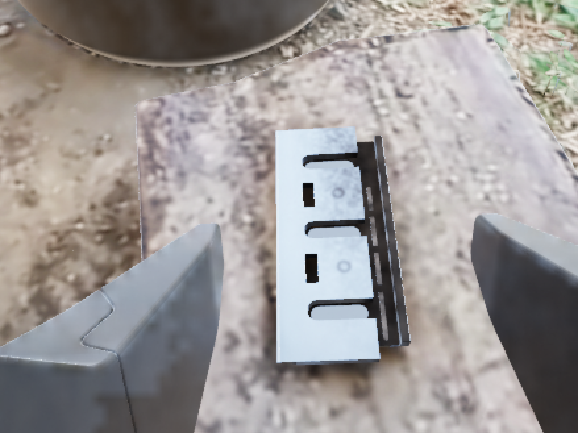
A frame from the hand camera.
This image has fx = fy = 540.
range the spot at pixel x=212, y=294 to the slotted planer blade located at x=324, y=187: 3.4in
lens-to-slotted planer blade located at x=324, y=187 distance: 6.9in
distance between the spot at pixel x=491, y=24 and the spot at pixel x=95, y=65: 8.9in
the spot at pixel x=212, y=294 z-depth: 3.8in
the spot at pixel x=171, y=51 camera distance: 10.9in
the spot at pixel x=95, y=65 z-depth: 11.9in
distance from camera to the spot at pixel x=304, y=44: 12.0in
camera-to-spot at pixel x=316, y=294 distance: 6.1in
